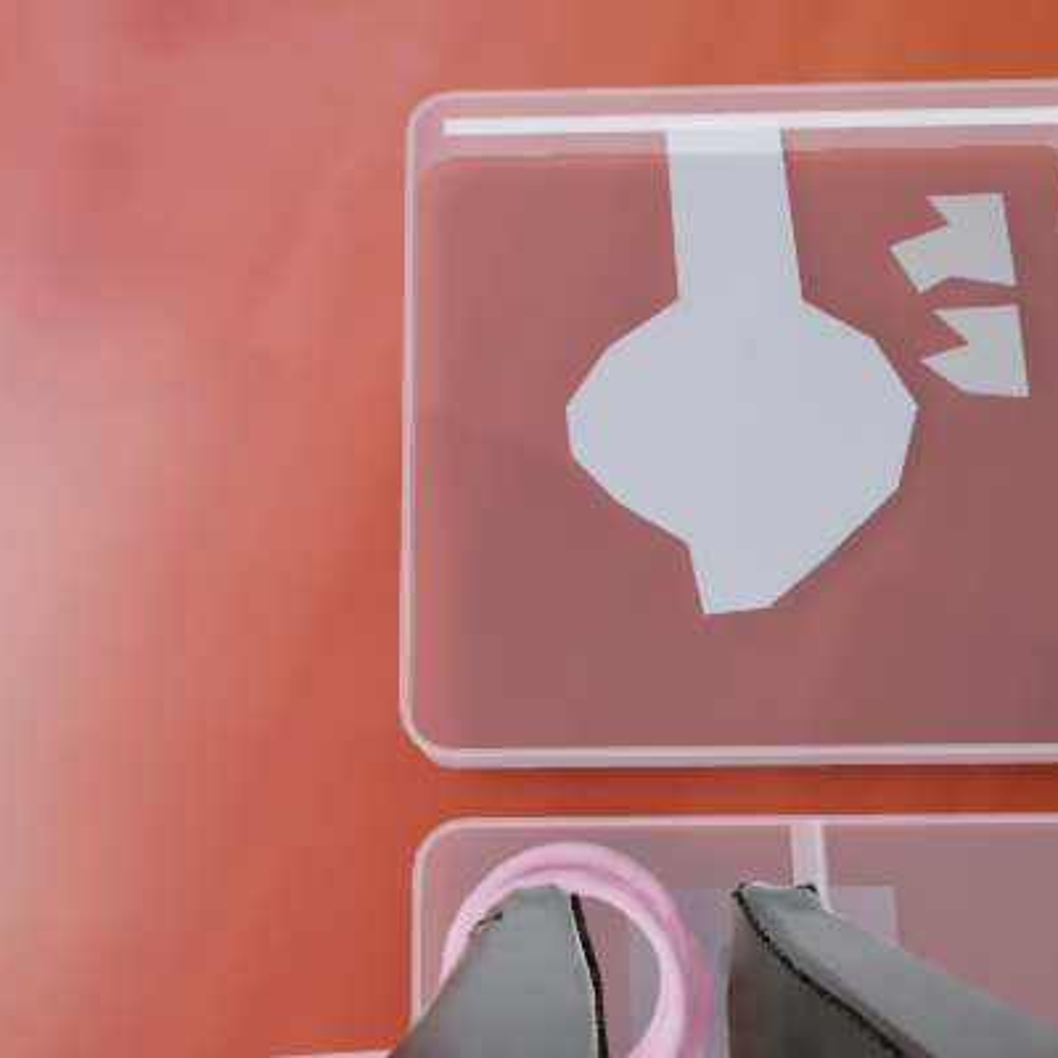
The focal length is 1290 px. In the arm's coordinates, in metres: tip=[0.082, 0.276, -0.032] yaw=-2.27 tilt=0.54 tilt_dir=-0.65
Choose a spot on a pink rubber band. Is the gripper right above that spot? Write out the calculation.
Pink rubber band: pixel (686, 948)
Going straight down, the gripper lands at: (607, 946)
Gap right in the image ≈ 0.006 m
Gap up in the image ≈ 0.001 m
Image right, in the arm's axes = (cos(yaw), sin(yaw)) = (cos(-2.27), sin(-2.27)) = (-0.644, -0.765)
Image up, in the arm's axes = (-sin(yaw), cos(yaw)) = (0.765, -0.644)
Move = gap right × image right + gap up × image up = 0.006 × (-0.644, -0.765) + 0.001 × (0.765, -0.644) = (-0.003, -0.005) m
Goal = tip + move = (0.082, 0.276) + (-0.003, -0.005) = (0.079, 0.271) m
Length of the move = √((-0.003)² + (-0.005)²) = 0.006 m
Lined up (within 0.02 m)? 0.006 < 0.02, so yes
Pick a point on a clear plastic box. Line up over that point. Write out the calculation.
Clear plastic box: pixel (929, 535)
Going straight down, the gripper lands at: (607, 946)
Gap right in the image ≈ 0.031 m
Gap up in the image ≈ 0.038 m
Image right, in the arm's axes = (cos(yaw), sin(yaw)) = (cos(-2.27), sin(-2.27)) = (-0.644, -0.765)
Image up, in the arm's axes = (-sin(yaw), cos(yaw)) = (0.765, -0.644)
Move = gap right × image right + gap up × image up = 0.031 × (-0.644, -0.765) + 0.038 × (0.765, -0.644) = (0.009, -0.048) m
Goal = tip + move = (0.082, 0.276) + (0.009, -0.048) = (0.091, 0.228) m
Length of the move = √(0.009² + (-0.048)²) = 0.049 m
Already lined up (within 0.02 m)? 0.049 ≥ 0.02, so no
